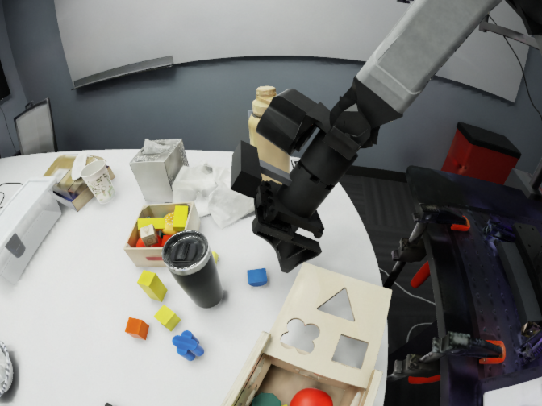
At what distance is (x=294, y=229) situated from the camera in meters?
0.403

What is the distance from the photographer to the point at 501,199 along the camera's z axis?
38.7 centimetres

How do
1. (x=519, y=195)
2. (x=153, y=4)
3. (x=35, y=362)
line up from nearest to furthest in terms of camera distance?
1. (x=35, y=362)
2. (x=519, y=195)
3. (x=153, y=4)

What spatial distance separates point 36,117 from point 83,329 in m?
1.568

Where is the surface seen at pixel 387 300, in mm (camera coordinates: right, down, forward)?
(145, 120, 270)

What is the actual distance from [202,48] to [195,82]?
0.907 ft

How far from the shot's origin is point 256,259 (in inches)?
19.07

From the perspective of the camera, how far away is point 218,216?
561mm

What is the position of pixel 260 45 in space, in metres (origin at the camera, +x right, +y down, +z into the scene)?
(-0.068, -0.966, 1.316)

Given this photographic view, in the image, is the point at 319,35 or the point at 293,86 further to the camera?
the point at 293,86

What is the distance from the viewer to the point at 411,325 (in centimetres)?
96.3

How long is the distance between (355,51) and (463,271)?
1.391m

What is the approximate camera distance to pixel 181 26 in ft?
4.213

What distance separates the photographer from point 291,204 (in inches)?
12.11

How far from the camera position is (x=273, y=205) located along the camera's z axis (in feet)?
0.977

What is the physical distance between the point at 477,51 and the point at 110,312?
80.22 inches

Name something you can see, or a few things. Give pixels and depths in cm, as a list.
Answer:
- black tumbler (203, 282): 34.1 cm
- chair (36, 130): 108.2 cm
- grey patterned tissue box (153, 185): 58.9 cm
- yellow cube (163, 312): 36.8 cm
- red rounded toy (316, 405): 23.6 cm

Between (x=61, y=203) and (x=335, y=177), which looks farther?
(x=61, y=203)
